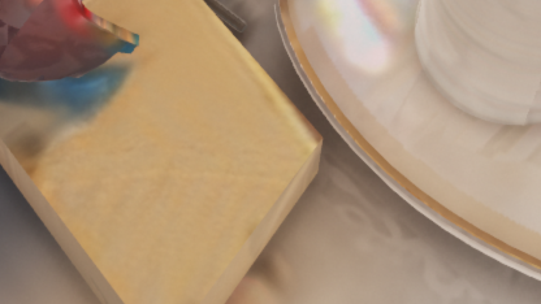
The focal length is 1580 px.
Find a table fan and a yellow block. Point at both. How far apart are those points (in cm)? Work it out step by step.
Table fan: at (540, 9), depth ≈ 49.9 cm
Yellow block: at (105, 161), depth ≈ 56.3 cm
Difference in the image plane ≈ 15.4 cm
Depth difference = 56.3 − 49.9 = 6.4 cm
Total distance = √(difference in the image plane² + depth difference²) = √(15.4² + 6.4²) = 16.7 cm
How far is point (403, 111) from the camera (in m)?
0.570
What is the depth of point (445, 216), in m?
0.570
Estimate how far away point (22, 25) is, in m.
0.540
